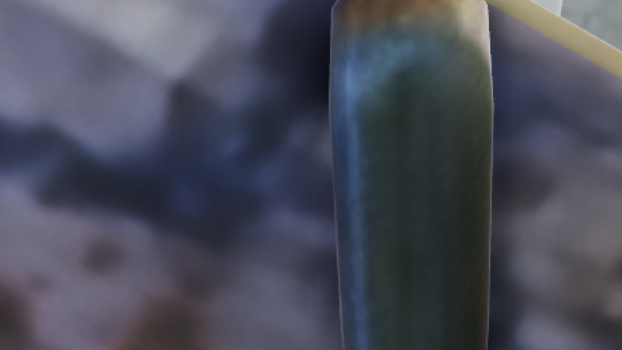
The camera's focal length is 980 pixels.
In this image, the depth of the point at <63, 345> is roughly 7.6in.
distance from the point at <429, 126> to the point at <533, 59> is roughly 1.3in
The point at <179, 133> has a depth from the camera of 7.3in.
